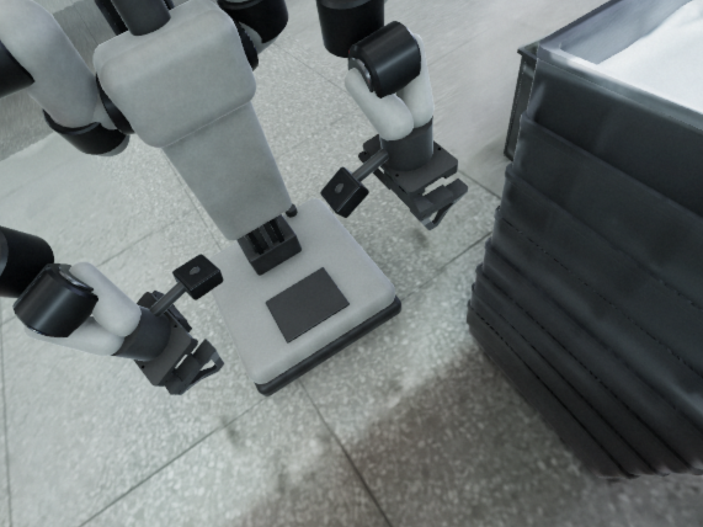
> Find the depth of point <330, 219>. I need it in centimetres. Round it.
About 117 centimetres
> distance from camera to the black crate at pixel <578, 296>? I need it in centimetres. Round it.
About 60 centimetres
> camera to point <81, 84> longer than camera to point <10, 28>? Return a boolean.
True
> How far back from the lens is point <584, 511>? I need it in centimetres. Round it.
About 87 centimetres
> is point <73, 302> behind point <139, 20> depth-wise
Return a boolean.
False
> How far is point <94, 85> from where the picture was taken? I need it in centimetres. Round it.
About 46 centimetres
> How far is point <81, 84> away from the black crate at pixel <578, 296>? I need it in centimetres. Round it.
About 76 centimetres
